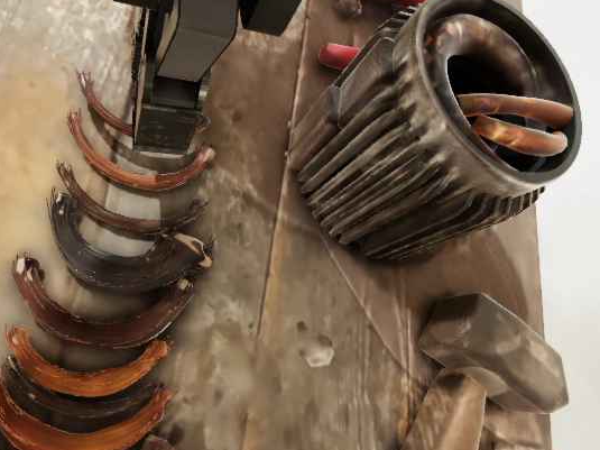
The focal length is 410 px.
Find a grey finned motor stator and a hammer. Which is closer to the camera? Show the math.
Grey finned motor stator: at (414, 139), depth ~ 20.9 cm
Hammer: at (515, 358), depth ~ 28.0 cm
Depths: 20.9 < 28.0
Answer: grey finned motor stator
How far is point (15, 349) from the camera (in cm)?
21.3
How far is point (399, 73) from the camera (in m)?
0.209
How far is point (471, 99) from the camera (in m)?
0.213
